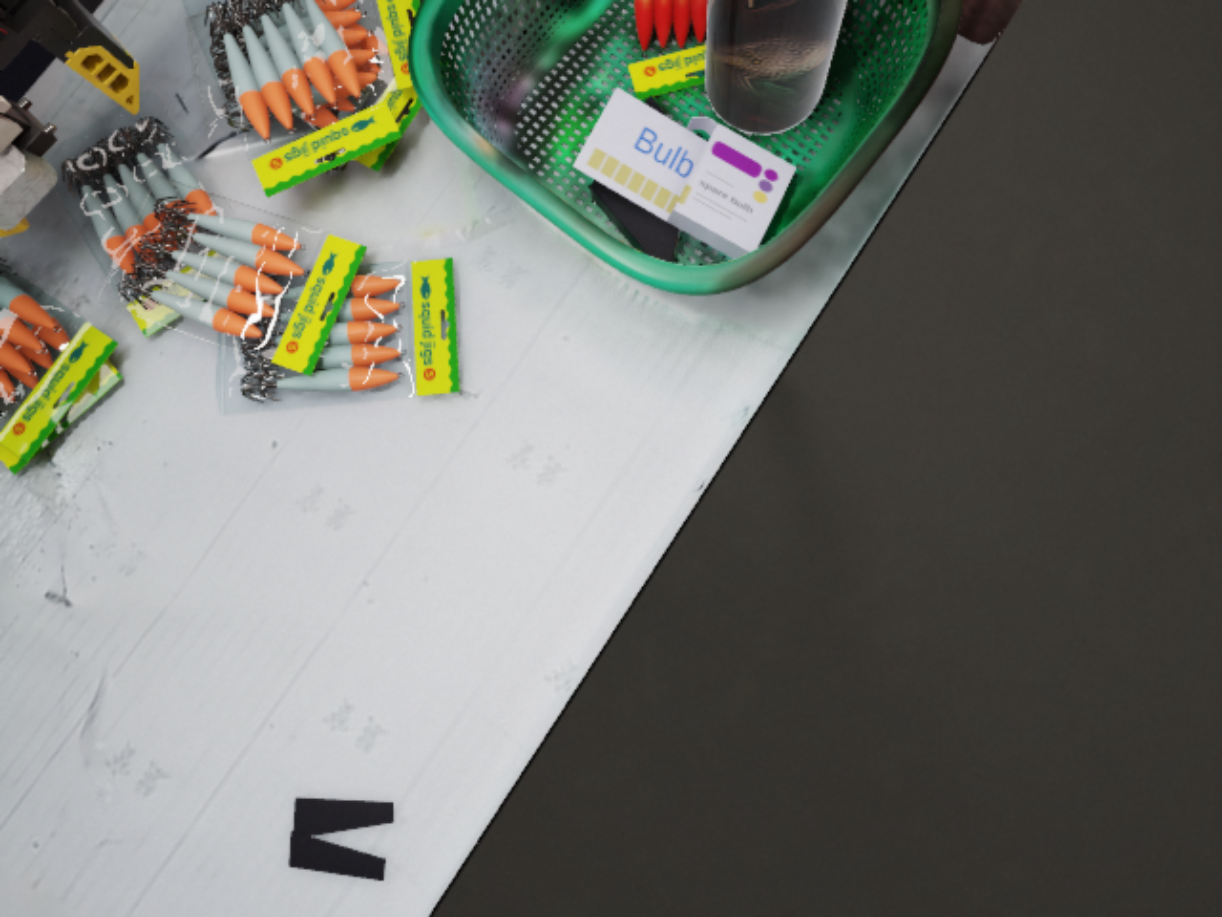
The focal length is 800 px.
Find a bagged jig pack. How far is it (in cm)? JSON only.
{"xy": [298, 130], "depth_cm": 52.2}
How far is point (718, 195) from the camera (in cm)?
52.0
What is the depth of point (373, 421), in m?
0.542
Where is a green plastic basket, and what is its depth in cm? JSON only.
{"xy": [818, 178], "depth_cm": 54.6}
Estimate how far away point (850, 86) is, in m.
0.560
